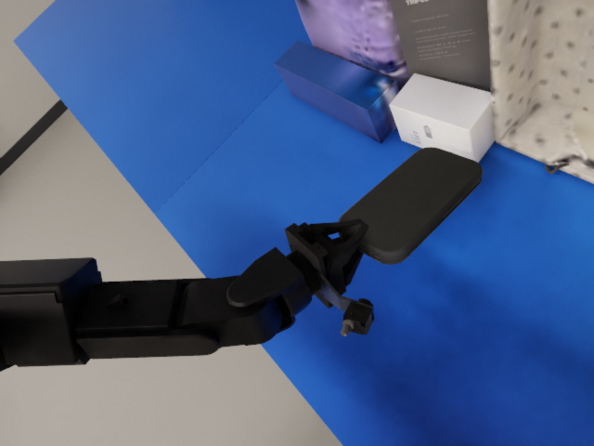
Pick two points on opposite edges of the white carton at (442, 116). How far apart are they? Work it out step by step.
Actual size ≈ 15.6 cm
Edges: (389, 103), (493, 129)
Size in the image = √((493 − 389)² + (129 − 103)²) = 107 px
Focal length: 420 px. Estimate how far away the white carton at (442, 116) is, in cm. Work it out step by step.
Distance from the camera = focal length × actual size / size in the image = 420 × 15.6 / 107 = 61.2 cm
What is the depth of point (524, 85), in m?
0.566
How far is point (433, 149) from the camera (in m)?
0.602
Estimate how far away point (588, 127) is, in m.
0.574
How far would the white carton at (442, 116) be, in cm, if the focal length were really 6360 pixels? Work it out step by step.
Distance from the camera = focal length × actual size / size in the image = 6360 × 15.6 / 107 = 927.3 cm
